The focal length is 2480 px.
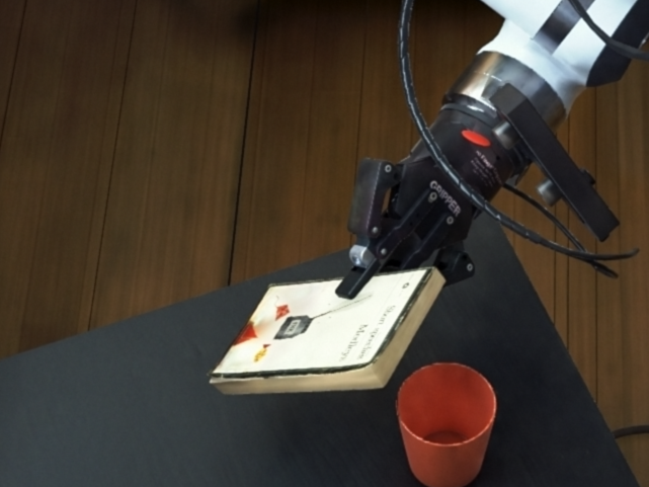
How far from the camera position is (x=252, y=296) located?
80.87 inches

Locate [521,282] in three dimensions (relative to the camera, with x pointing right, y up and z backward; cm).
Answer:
(16.4, -3.3, -205.3)

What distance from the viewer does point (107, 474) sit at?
1.954 m

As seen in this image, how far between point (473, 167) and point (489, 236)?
0.634 ft

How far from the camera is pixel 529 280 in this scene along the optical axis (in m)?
2.054

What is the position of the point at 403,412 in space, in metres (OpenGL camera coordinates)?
(0.061, -0.130, -1.909)

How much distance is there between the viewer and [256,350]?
190.1cm

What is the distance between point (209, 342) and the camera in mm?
2027

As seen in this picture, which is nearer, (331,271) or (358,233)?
(358,233)

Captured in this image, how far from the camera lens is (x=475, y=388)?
75.25 inches

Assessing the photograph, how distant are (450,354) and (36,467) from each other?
34.5cm

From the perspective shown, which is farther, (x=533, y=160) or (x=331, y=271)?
(x=331, y=271)

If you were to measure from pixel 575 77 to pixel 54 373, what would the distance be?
1.593 ft

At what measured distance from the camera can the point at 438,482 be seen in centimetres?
191.6

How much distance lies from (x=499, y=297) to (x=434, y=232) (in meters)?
0.160

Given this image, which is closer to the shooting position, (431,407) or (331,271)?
(431,407)

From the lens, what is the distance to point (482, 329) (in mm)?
2026
